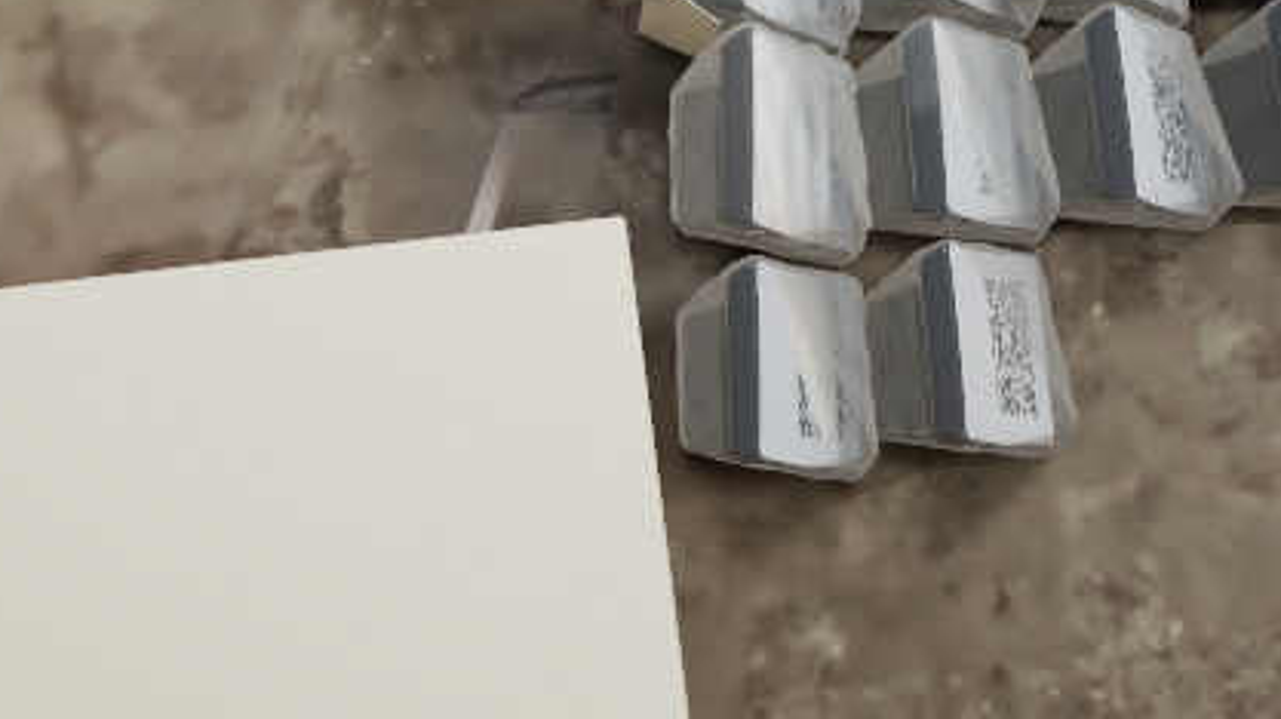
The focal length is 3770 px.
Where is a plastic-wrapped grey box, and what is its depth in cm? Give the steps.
Pixel: (963, 382)
Opposite edges: (952, 239), (980, 451)
Size in the image = √((980 − 952)² + (451 − 239)²) = 214 px
Physical size ≈ 10.1 cm
Distance = focal length × physical size / size in the image = 3770 × 10.1 / 214 = 177.9 cm
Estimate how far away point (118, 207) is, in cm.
195.0
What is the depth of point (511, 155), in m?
1.95
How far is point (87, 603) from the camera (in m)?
1.67
